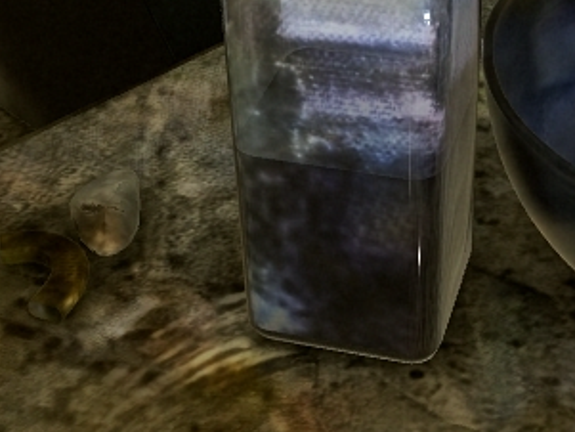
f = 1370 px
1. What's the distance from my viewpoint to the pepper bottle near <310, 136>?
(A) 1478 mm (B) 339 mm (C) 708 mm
(B) 339 mm
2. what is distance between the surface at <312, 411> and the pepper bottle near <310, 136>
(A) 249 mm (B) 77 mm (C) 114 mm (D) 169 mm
(B) 77 mm
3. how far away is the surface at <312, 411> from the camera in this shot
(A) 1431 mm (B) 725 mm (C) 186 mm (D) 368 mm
(D) 368 mm
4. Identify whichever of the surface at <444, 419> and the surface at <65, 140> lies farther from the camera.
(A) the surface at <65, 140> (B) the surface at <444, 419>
(A) the surface at <65, 140>
